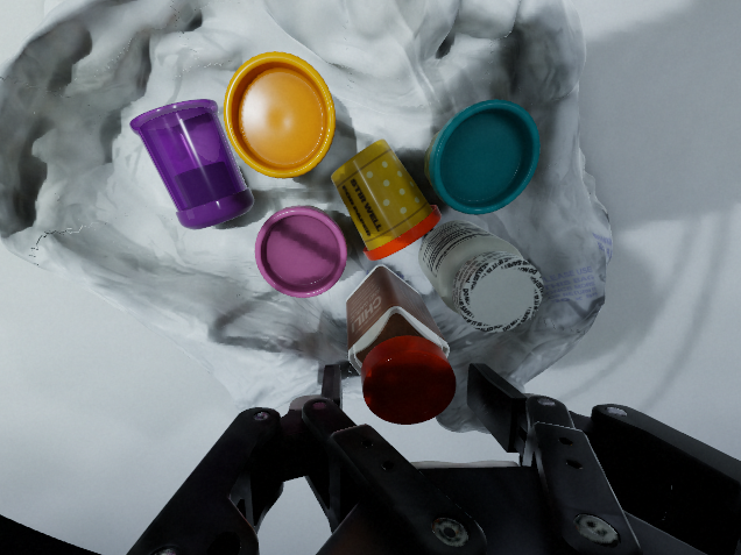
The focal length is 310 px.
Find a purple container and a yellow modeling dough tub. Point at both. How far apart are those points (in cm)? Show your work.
Purple container: pixel (171, 137), depth ≈ 15.5 cm
Yellow modeling dough tub: pixel (386, 192), depth ≈ 17.0 cm
Offset across the image ≈ 11.0 cm
Depth offset = 17.0 - 15.5 = 1.5 cm
Total distance = sqrt(offset across the image^2 + depth offset^2) = sqrt(11.0^2 + 1.5^2) = 11.1 cm
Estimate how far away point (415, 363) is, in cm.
14.0
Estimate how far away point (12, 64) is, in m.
0.126
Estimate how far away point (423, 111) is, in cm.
17.3
